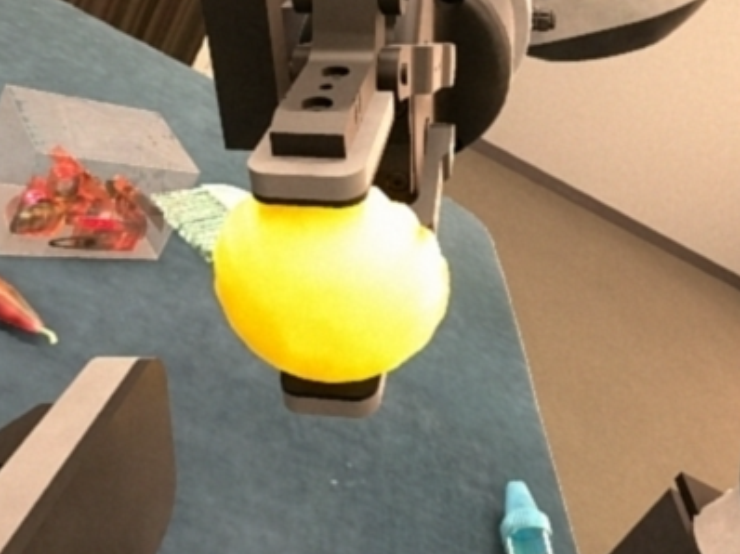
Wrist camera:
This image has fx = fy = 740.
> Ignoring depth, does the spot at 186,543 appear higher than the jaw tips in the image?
no
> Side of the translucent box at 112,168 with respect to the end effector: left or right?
left
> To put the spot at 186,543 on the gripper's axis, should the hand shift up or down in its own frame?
down
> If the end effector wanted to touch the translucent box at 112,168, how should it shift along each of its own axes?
left: 7.6 inches, down: 2.7 inches, forward: 14.9 inches
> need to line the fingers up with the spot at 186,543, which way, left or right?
left
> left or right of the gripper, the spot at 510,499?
right
